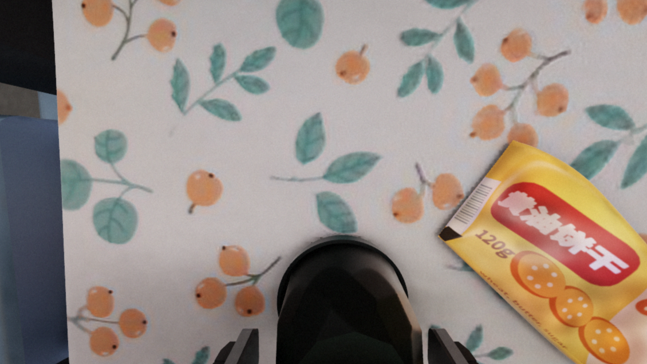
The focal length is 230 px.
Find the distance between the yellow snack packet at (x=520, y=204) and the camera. Somewhere near 5.4 in.
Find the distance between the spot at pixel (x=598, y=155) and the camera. Somewhere near 5.8 in.
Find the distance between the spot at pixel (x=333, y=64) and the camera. Somewhere near 5.8 in.
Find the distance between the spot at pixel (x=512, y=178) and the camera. Somewhere near 5.4 in.
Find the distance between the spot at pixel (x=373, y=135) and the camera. Somewhere near 6.0 in.
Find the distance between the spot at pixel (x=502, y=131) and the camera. Somewhere near 5.8 in.
